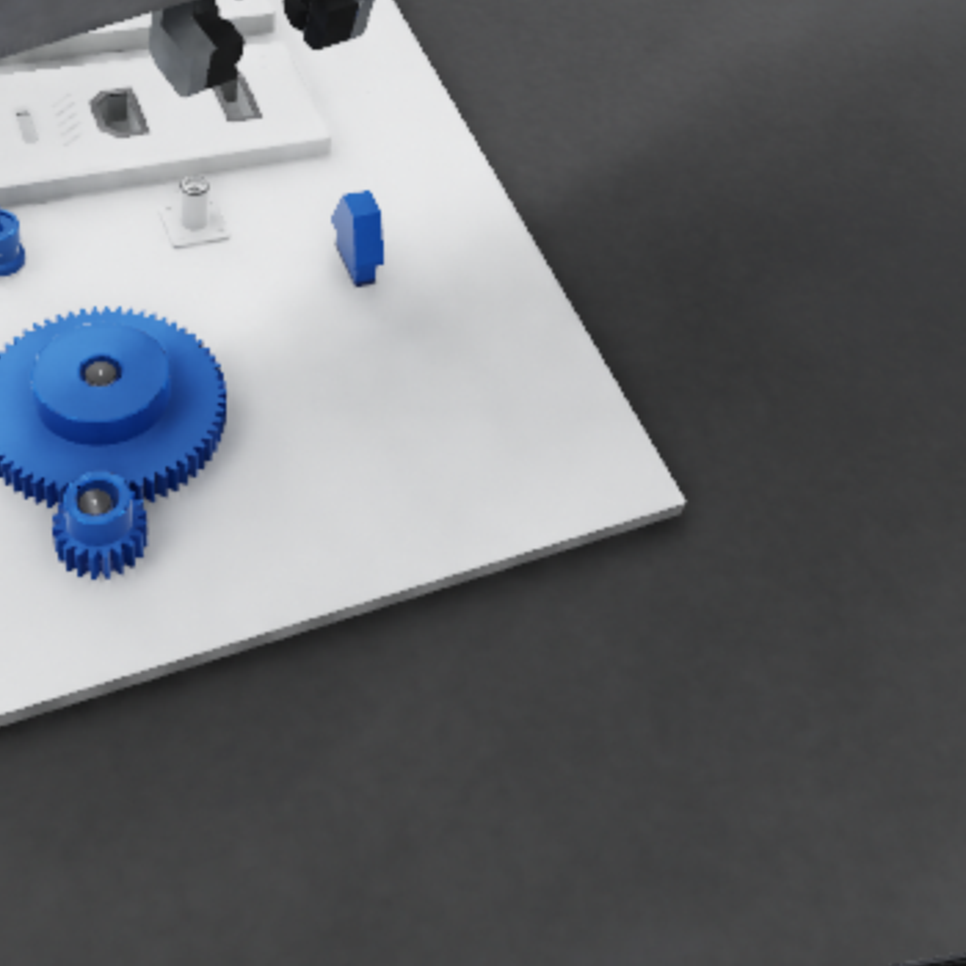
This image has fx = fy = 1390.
A grasp on the blue gear at (75, 539) requires a jaw opening of about 2.2cm.
Between the small blue block and the large blue disc gear at (53, 409), the lens is nearest to the large blue disc gear.
The depth of the blue gear at (75, 539) is 33.6cm.
